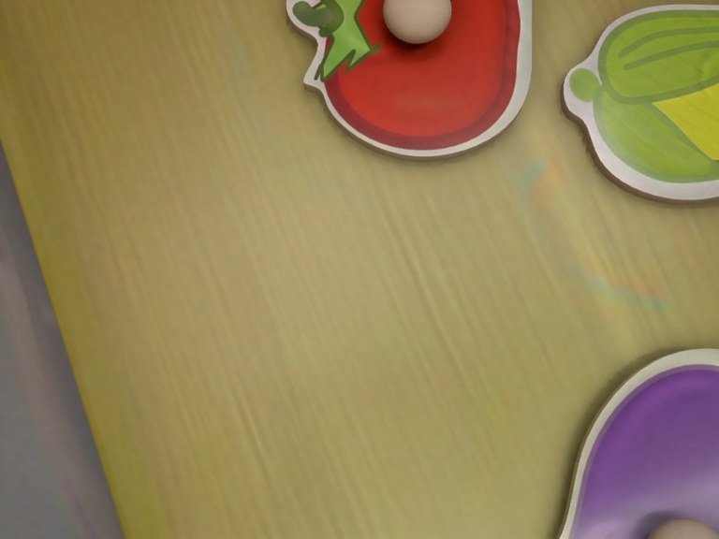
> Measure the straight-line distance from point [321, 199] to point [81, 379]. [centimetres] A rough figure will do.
~6 centimetres
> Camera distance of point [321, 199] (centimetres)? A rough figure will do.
Approximately 19 centimetres.
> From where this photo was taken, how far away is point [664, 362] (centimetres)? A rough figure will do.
17 centimetres.
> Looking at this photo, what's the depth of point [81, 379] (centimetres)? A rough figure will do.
Around 18 centimetres.
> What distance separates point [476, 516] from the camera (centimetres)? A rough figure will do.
It's about 18 centimetres away.
